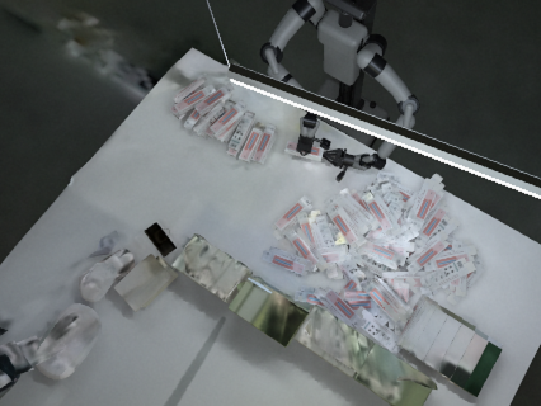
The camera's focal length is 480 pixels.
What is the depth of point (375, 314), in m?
2.133
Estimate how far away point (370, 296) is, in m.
2.138
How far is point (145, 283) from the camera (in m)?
2.145
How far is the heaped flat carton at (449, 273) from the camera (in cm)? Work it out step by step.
Physical size ≈ 24.8 cm
Opposite edges: (423, 286), (472, 262)
Size in pixels = √((472 − 423)² + (286 − 262)²) = 55 px
Distance = focal length × physical size ÷ size in pixels = 480 × 24.8 ÷ 55 = 216.4 cm
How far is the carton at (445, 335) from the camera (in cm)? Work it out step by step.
Physical size ≈ 25.6 cm
Opposite edges: (429, 366), (457, 314)
Size in pixels = √((457 − 429)² + (366 − 314)²) = 59 px
Distance = focal length × physical size ÷ size in pixels = 480 × 25.6 ÷ 59 = 208.3 cm
